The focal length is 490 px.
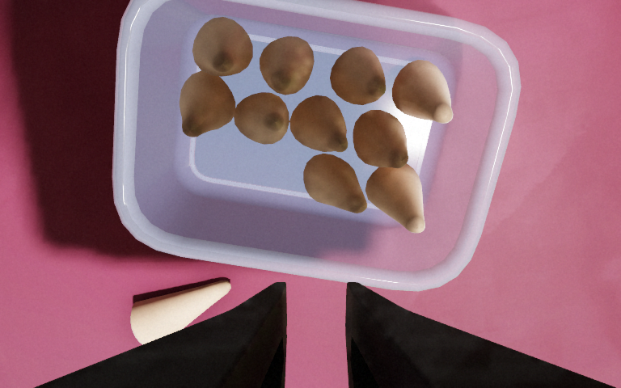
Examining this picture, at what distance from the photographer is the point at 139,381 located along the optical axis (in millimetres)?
48

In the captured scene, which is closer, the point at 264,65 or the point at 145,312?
the point at 264,65

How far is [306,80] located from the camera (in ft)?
0.507

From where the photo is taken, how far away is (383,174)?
0.164 m

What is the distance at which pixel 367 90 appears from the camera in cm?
12.9

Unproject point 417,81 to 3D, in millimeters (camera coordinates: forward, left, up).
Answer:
(146, -32, 34)

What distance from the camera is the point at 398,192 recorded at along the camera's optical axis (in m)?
0.152

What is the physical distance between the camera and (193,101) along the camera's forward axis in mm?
142

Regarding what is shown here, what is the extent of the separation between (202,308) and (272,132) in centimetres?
8.2

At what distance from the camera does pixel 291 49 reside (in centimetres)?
14.4

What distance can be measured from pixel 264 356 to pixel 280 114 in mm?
74

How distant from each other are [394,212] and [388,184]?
13 mm

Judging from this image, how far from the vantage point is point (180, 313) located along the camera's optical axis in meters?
0.181

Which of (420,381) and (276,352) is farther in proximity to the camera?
(276,352)

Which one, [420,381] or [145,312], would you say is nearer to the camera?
[420,381]

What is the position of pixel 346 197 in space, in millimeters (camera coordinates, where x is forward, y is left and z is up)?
(140, -10, -1)

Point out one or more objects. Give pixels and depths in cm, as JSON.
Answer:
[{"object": "tan incense cone", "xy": [369, 140], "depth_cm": 15.0}]

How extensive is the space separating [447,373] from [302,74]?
0.108 metres
